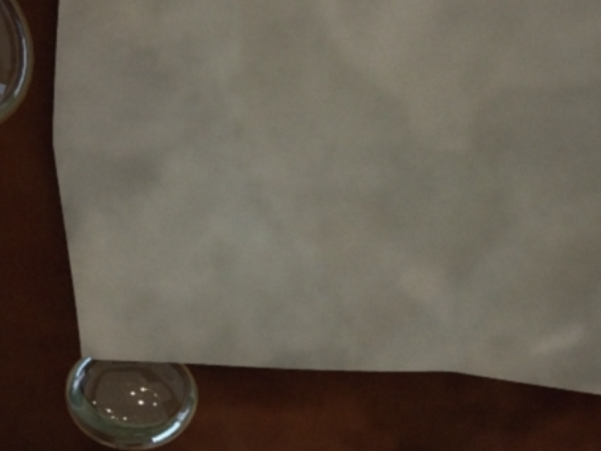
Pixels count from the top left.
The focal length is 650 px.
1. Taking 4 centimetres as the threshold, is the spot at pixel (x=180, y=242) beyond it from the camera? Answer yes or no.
Yes
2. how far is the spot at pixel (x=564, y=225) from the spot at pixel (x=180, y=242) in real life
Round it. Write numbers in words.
Five centimetres
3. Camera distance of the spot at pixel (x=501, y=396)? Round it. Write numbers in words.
Ten centimetres
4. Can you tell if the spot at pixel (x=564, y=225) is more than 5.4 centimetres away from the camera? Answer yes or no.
Yes
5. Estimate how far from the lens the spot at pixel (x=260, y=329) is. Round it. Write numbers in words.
Eight centimetres
